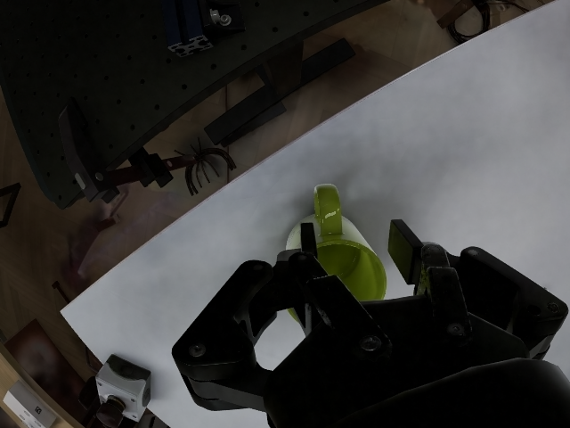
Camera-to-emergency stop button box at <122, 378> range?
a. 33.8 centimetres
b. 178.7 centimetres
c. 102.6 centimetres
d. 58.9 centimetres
a
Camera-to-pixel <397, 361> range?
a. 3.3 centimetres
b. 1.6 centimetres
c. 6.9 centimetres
c
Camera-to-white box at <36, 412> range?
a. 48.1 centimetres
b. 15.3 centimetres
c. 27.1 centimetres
a
